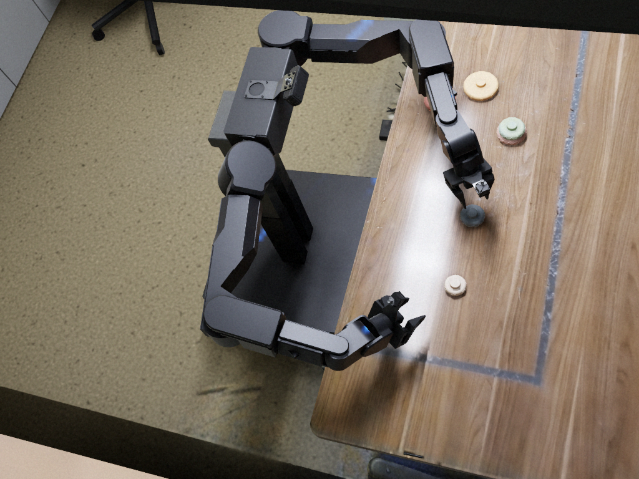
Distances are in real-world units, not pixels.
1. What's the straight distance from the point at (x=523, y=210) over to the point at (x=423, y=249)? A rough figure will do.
0.3 m
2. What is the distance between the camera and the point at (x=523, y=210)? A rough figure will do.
1.8 m
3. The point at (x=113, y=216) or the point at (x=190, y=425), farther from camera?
the point at (x=113, y=216)
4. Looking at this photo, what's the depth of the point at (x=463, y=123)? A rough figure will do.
1.7 m
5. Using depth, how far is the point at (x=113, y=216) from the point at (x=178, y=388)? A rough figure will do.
0.8 m
